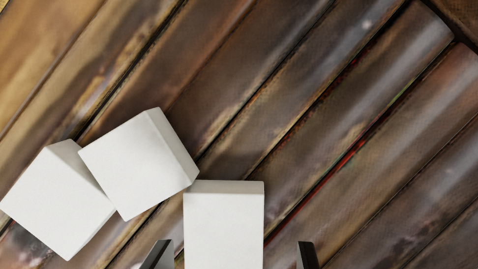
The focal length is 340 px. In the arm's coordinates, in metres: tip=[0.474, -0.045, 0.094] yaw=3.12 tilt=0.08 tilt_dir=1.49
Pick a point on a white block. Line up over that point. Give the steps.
White block: at (45, 199)
Spot straight below the gripper: (240, 226)
Offset right in the picture ≈ -0.107 m
Offset up in the picture ≈ 0.014 m
Picture right, in the arm's axes = (cos(yaw), sin(yaw)) = (cos(3.12), sin(3.12)) = (-1.000, 0.022)
Picture up, in the arm's axes = (-sin(yaw), cos(yaw)) = (-0.022, -1.000)
Move = offset right × picture right + offset up × picture up = -0.107 × (-1.000, 0.022) + 0.014 × (-0.022, -1.000) = (0.107, -0.016) m
Target = tip + move = (0.474, -0.045) + (0.107, -0.016) = (0.581, -0.061) m
Distance to move = √(0.107² + (-0.016)²) = 0.108 m
Lined up already (within 0.02 m)? 0.108 ≥ 0.02, so no
